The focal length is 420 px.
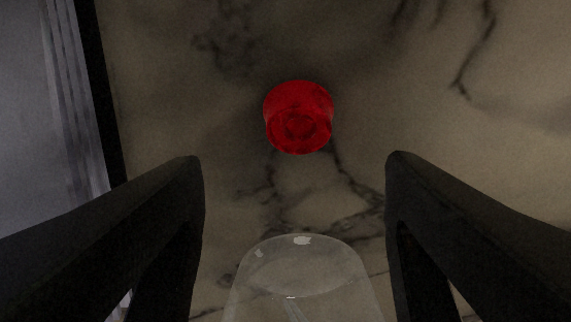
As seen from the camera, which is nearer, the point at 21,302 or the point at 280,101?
the point at 21,302

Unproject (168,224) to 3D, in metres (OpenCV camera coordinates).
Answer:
(-0.019, 0.010, 0.067)

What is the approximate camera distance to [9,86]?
8.5 centimetres

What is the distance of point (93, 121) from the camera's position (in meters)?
0.106

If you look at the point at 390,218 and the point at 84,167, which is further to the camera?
the point at 84,167

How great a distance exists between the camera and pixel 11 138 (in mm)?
94

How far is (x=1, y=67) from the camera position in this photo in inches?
3.23

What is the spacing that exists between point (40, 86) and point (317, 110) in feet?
0.191

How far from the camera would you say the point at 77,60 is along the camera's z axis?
93 mm

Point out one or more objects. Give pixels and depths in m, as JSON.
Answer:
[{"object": "red vial cap", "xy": [309, 105], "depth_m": 0.096}]

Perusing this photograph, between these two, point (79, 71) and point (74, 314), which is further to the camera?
point (79, 71)

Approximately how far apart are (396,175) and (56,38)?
0.237 feet

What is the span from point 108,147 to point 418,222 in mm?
86

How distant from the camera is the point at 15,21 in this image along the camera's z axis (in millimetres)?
76

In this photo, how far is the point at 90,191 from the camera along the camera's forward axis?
11.8 centimetres

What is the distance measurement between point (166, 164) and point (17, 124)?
39 mm

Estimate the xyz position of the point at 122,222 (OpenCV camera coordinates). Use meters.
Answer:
(-0.020, 0.007, 0.051)

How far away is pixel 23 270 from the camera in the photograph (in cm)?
3.9
